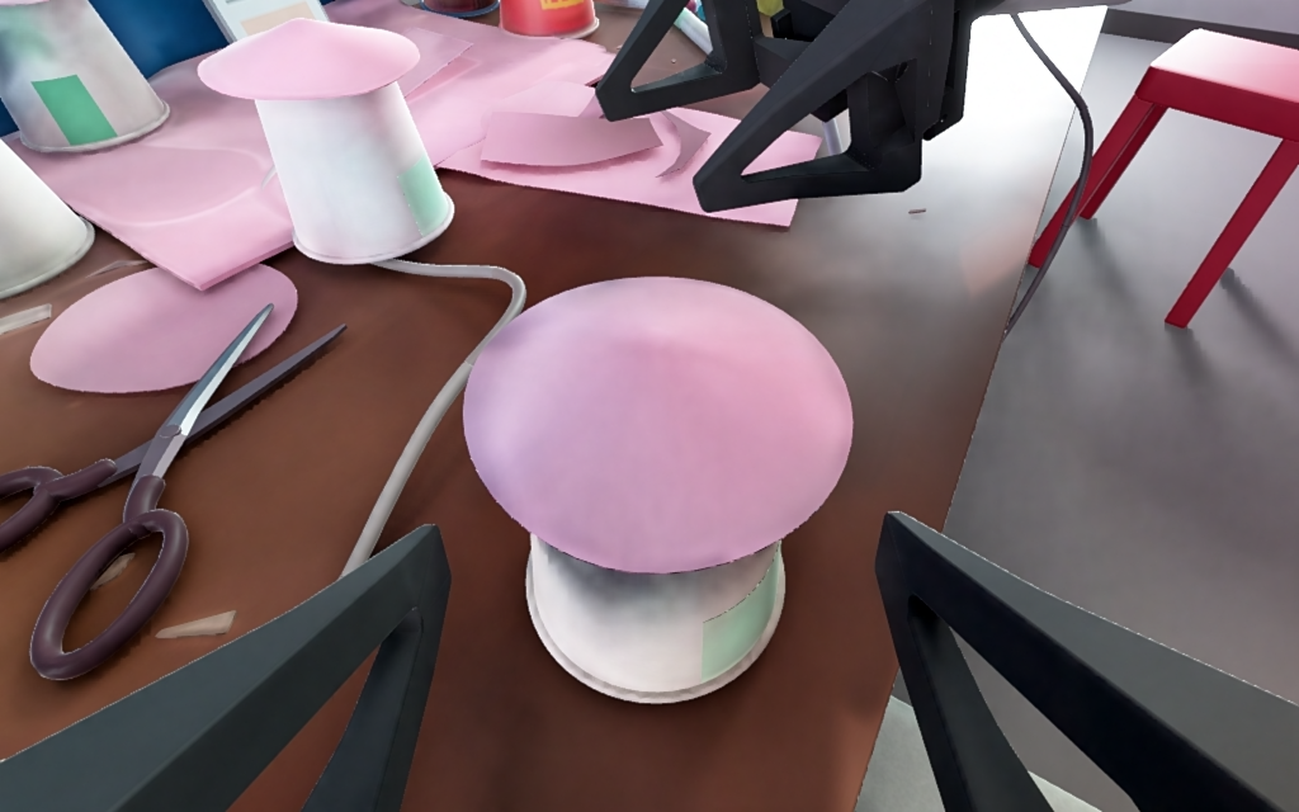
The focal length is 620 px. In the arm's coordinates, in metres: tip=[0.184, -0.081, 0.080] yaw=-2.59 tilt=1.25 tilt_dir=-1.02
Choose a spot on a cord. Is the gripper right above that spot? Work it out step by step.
Cord: at (1064, 83)
Where the gripper would land: (659, 655)
Gap right in the image ≈ 0.255 m
Gap up in the image ≈ 0.336 m
Image right, in the arm's axes = (cos(yaw), sin(yaw)) = (cos(-2.59), sin(-2.59)) = (-0.852, -0.524)
Image up, in the arm's axes = (-sin(yaw), cos(yaw)) = (0.524, -0.852)
Move = gap right * image right + gap up * image up = 0.255 * (-0.852, -0.524) + 0.336 * (0.524, -0.852) = (-0.041, -0.420) m
Target = tip + move = (0.184, -0.081) + (-0.041, -0.420) = (0.143, -0.501) m
Distance to move = sqrt((-0.041)^2 + (-0.420)^2) = 0.422 m
Lined up (within 0.02 m)? 0.422 >= 0.02, so no
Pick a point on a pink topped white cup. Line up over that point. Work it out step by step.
Pink topped white cup: at (400, 203)
Where the gripper would land: (659, 655)
Gap right in the image ≈ -0.103 m
Gap up in the image ≈ 0.177 m
Image right, in the arm's axes = (cos(yaw), sin(yaw)) = (cos(-2.59), sin(-2.59)) = (-0.852, -0.524)
Image up, in the arm's axes = (-sin(yaw), cos(yaw)) = (0.524, -0.852)
Move = gap right * image right + gap up * image up = -0.103 * (-0.852, -0.524) + 0.177 * (0.524, -0.852) = (0.181, -0.097) m
Target = tip + move = (0.184, -0.081) + (0.181, -0.097) = (0.365, -0.178) m
Distance to move = sqrt(0.181^2 + (-0.097)^2) = 0.205 m
Lined up before the move (within 0.02 m)? 0.205 >= 0.02, so no
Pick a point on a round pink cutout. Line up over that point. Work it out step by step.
Round pink cutout: at (99, 352)
Where the gripper would land: (659, 655)
Gap right in the image ≈ -0.208 m
Gap up in the image ≈ 0.115 m
Image right, in the arm's axes = (cos(yaw), sin(yaw)) = (cos(-2.59), sin(-2.59)) = (-0.852, -0.524)
Image up, in the arm's axes = (-sin(yaw), cos(yaw)) = (0.524, -0.852)
Move = gap right * image right + gap up * image up = -0.208 * (-0.852, -0.524) + 0.115 * (0.524, -0.852) = (0.237, 0.011) m
Target = tip + move = (0.184, -0.081) + (0.237, 0.011) = (0.421, -0.070) m
Distance to move = sqrt(0.237^2 + 0.011^2) = 0.237 m
Lined up before the move (within 0.02 m)? 0.237 >= 0.02, so no
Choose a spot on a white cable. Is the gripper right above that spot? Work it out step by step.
White cable: at (358, 556)
Where the gripper would land: (659, 655)
Gap right in the image ≈ -0.083 m
Gap up in the image ≈ 0.026 m
Image right, in the arm's axes = (cos(yaw), sin(yaw)) = (cos(-2.59), sin(-2.59)) = (-0.852, -0.524)
Image up, in the arm's axes = (-sin(yaw), cos(yaw)) = (0.524, -0.852)
Move = gap right * image right + gap up * image up = -0.083 * (-0.852, -0.524) + 0.026 * (0.524, -0.852) = (0.084, 0.021) m
Target = tip + move = (0.184, -0.081) + (0.084, 0.021) = (0.268, -0.060) m
Distance to move = sqrt(0.084^2 + 0.021^2) = 0.087 m
Lined up (within 0.02 m)? 0.087 >= 0.02, so no
